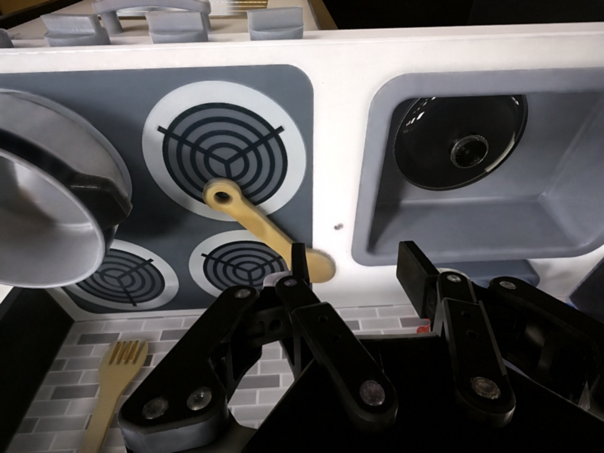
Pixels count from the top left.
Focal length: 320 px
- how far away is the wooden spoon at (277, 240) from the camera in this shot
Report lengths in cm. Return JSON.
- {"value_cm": 28.6}
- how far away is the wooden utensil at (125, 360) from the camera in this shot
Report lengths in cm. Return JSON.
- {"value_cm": 33.0}
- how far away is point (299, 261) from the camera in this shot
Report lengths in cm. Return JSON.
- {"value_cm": 14.4}
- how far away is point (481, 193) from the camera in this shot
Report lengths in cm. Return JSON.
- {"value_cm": 36.2}
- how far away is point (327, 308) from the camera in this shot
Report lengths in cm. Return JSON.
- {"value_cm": 9.9}
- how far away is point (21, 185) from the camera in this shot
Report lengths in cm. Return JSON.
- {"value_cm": 24.1}
